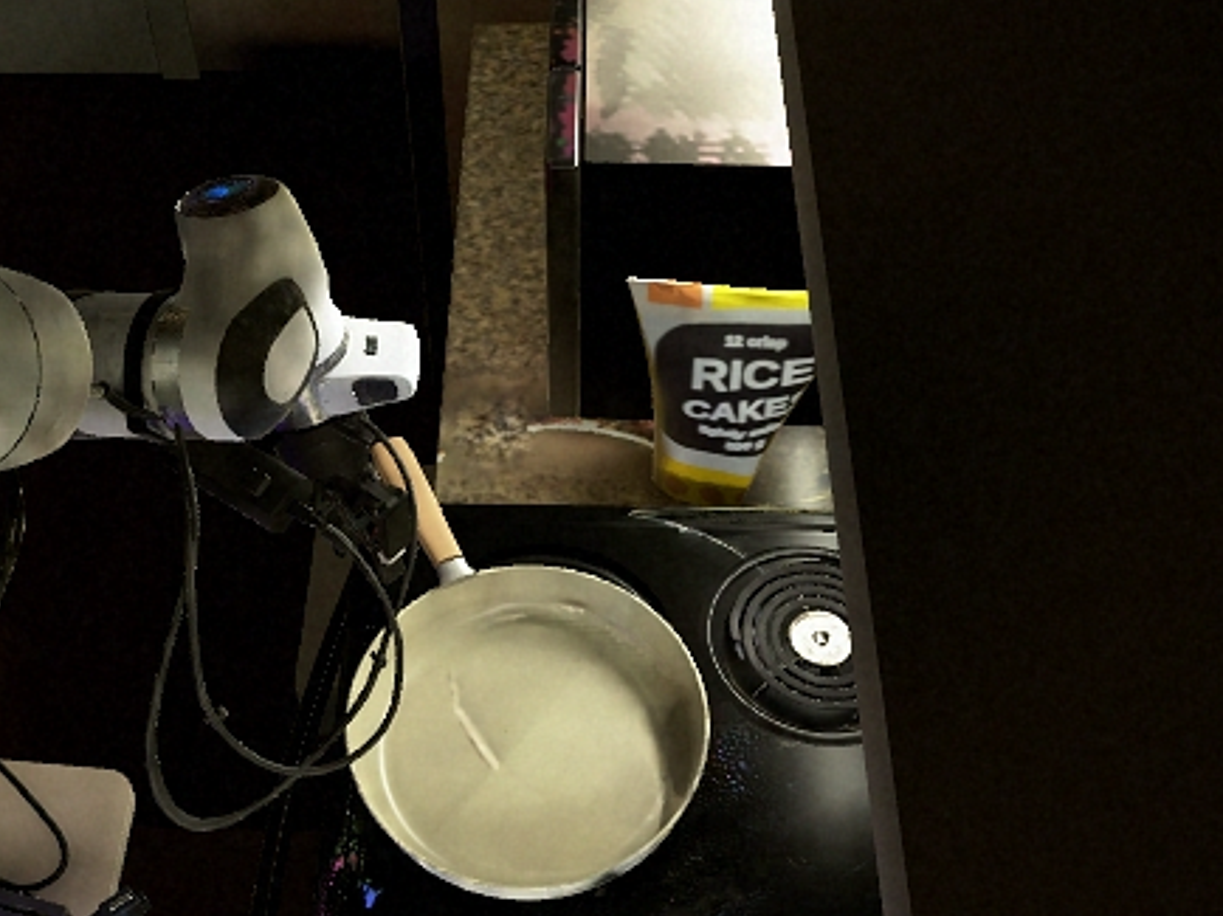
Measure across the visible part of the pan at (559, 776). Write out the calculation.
Actual span ≈ 27.0 cm
Opposite edges: (392, 839), (574, 570)
Apparent span = √((574 - 392)² + (839 - 570)²) = 325 px
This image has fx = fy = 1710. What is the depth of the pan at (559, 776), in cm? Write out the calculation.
Depth = focal length · actual span / apparent span = 1710 · 27.0 / 325 = 142.1 cm
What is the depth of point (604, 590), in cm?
142.3
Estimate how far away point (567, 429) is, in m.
1.682
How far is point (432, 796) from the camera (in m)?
1.363
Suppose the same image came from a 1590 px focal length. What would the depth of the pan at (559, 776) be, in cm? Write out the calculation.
Depth = focal length · actual span / apparent span = 1590 · 27.0 / 325 = 132.1 cm
